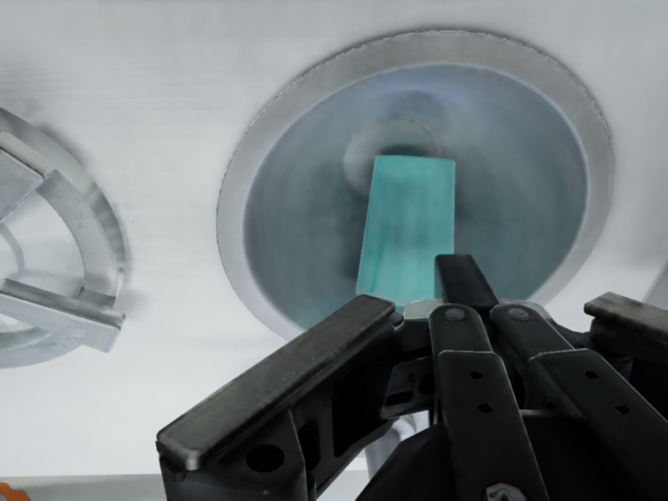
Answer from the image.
Comparing the surface at (37, 389) with the surface at (149, 96), the nearer to the camera is the surface at (149, 96).
distance from the surface at (164, 164) to the surface at (37, 389) is roughly 15.2 cm
Of the surface at (275, 19) and the surface at (164, 164), the shallower in depth is the surface at (275, 19).
From the surface at (149, 96) to the surface at (275, 19) it is 5.1 cm.
From the viewpoint of this photo, the surface at (585, 338) is 12.0 cm away.
A string stretched from the surface at (59, 393) to the surface at (585, 338) would measure 25.5 cm.
The camera depth at the surface at (59, 393) is 27.3 cm.
